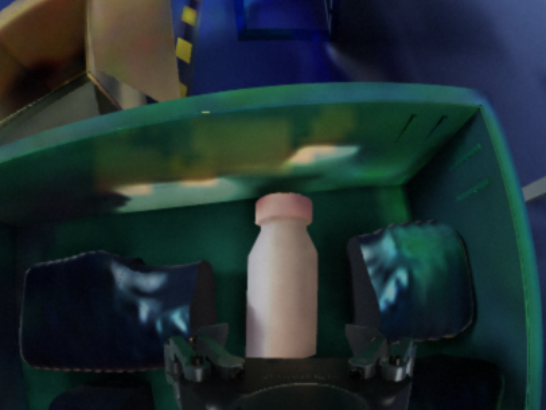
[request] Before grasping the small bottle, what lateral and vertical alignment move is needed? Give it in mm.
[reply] 3 millimetres to the left, 33 millimetres up.
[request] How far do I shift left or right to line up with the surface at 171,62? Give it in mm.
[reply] 155 millimetres to the left.
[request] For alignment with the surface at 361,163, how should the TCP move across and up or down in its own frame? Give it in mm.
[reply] 78 millimetres to the right, 139 millimetres up.
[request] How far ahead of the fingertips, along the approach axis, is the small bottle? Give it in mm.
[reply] About 56 millimetres.
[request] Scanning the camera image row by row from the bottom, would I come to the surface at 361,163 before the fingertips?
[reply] No.
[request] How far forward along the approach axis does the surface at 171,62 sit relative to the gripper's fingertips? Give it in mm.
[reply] About 163 millimetres.
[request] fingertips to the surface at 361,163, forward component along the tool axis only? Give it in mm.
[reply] About 83 millimetres.
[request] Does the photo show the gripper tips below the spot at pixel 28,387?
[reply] No.
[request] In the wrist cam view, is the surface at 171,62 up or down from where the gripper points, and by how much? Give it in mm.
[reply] 312 millimetres up.
